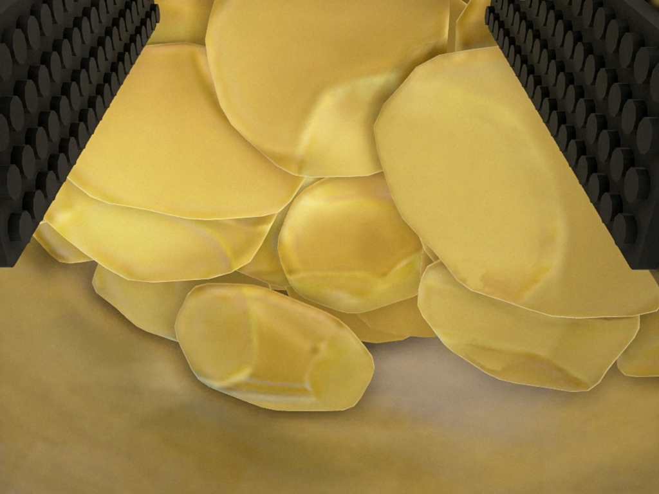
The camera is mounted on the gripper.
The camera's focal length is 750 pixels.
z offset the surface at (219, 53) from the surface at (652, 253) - 7.1 centimetres
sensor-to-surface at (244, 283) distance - 19.4 centimetres
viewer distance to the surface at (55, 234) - 19.9 centimetres
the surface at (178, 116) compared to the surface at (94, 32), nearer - The surface at (94, 32)
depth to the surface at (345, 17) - 13.4 centimetres
